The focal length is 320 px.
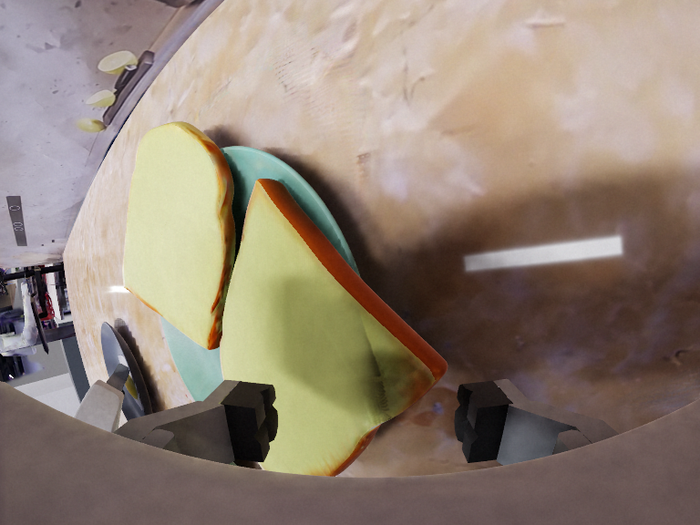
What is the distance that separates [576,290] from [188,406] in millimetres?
119

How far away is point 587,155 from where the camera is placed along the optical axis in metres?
0.079

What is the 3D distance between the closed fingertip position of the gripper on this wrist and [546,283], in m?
0.070

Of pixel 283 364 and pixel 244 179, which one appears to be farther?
pixel 244 179

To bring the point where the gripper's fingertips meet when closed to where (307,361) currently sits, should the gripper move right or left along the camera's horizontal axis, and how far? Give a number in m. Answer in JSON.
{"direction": "left", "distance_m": 0.020}

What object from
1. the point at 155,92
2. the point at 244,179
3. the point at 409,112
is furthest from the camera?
the point at 155,92

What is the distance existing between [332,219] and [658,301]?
119 mm

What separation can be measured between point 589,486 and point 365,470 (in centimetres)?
14.7

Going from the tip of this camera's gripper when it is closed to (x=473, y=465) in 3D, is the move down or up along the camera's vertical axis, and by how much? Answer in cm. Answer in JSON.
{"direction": "down", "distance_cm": 4.6}

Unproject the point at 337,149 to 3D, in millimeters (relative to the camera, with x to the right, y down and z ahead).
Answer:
(-5, -49, 131)

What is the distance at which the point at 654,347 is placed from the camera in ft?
0.231

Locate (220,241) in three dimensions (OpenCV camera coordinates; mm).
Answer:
(-64, -10, 148)

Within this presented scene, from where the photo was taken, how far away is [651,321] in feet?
0.234

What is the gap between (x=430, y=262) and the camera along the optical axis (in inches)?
4.53

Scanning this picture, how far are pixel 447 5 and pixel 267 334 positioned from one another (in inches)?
6.11

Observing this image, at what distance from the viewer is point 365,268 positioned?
13.1cm

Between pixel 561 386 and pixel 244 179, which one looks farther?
pixel 244 179

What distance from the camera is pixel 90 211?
40.6 centimetres

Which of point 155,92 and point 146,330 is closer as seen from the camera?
point 155,92

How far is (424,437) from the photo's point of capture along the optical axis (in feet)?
0.406

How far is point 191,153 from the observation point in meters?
0.136

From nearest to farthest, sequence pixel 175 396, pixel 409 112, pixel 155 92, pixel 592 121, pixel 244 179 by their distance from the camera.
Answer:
1. pixel 592 121
2. pixel 409 112
3. pixel 244 179
4. pixel 155 92
5. pixel 175 396

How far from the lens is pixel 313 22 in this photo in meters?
0.130

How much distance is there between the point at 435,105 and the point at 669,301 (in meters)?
0.110

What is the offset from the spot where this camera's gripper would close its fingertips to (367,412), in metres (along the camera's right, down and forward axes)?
(0.001, 0.003, 0.003)

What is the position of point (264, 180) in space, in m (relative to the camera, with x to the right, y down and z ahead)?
(-0.034, -0.033, 0.121)

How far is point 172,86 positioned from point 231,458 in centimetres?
27.3
